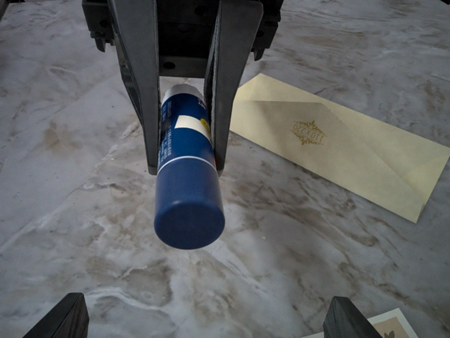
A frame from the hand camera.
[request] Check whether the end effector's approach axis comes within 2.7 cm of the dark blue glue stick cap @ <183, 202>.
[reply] yes
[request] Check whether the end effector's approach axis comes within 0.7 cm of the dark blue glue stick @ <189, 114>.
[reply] no
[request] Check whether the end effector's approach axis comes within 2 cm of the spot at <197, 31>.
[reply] no
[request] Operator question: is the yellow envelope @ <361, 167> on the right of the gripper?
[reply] yes
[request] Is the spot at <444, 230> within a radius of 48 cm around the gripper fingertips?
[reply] yes
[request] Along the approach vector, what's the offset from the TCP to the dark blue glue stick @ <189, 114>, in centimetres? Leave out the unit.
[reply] 9.5
